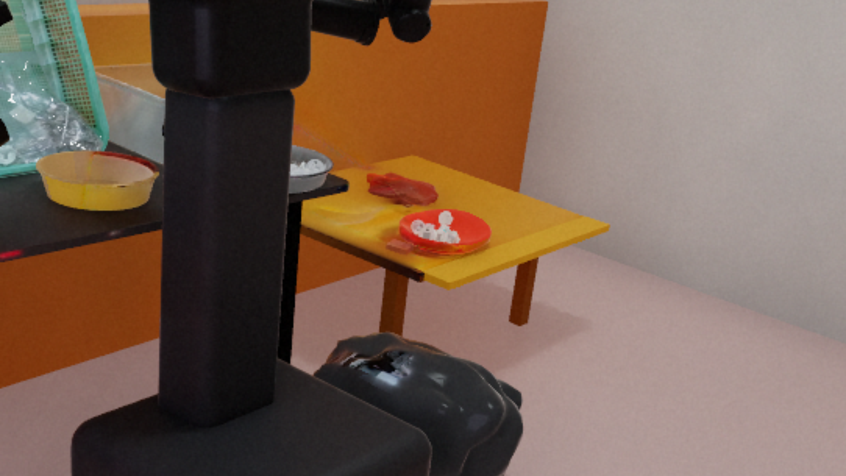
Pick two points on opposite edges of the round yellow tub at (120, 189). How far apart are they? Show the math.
Actual span ≈ 18.4 cm
Opposite edges: (42, 181), (154, 181)
Span in the image = 154 − 42 = 112 px
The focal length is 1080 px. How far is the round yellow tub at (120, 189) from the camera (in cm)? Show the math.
Depth = focal length × actual span ÷ span in the image = 1080 × 18.4 ÷ 112 = 177.4 cm
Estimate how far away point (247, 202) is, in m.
1.744
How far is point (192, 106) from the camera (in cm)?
165.8
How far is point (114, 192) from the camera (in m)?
1.843
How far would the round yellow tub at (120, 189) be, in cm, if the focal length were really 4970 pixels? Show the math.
Depth = focal length × actual span ÷ span in the image = 4970 × 18.4 ÷ 112 = 816.5 cm
